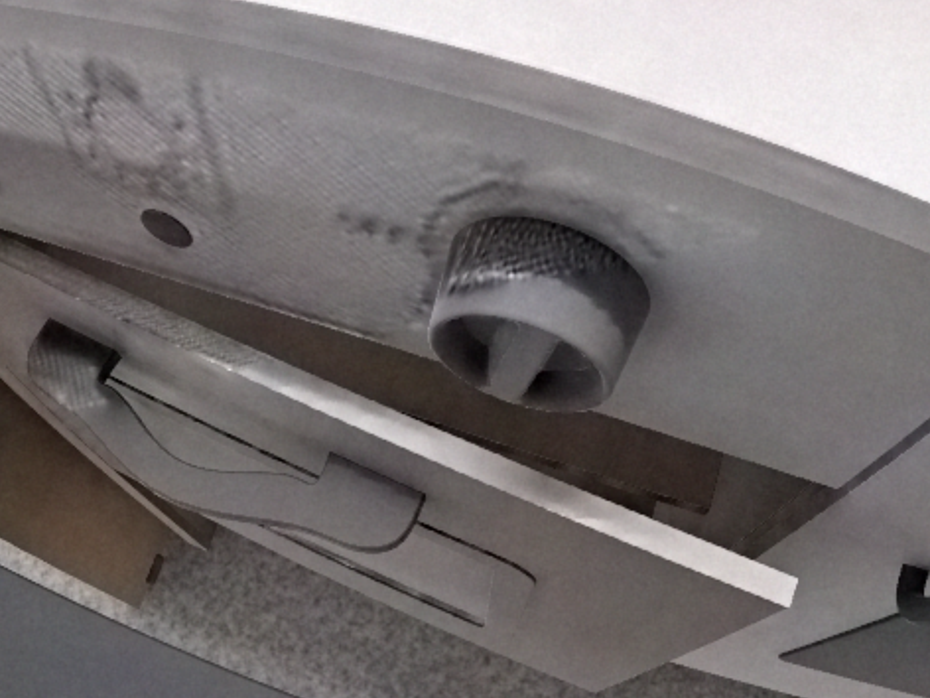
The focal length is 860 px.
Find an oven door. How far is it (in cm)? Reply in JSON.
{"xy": [272, 456], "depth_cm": 26.7}
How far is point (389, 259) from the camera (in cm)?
16.9
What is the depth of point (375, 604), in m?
0.73
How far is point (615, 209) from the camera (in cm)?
13.5
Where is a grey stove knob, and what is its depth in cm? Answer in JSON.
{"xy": [501, 284], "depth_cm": 13.9}
